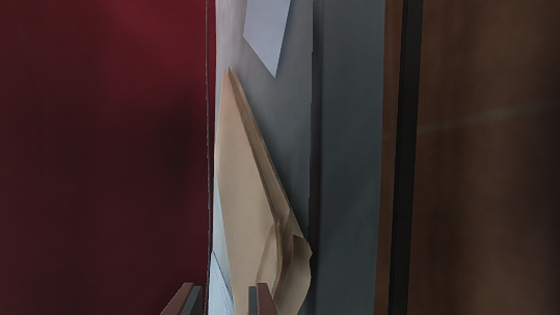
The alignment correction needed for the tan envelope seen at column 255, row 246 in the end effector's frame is 0.012 meters right and 0.015 meters up.
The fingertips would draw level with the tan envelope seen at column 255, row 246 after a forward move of 0.041 meters.
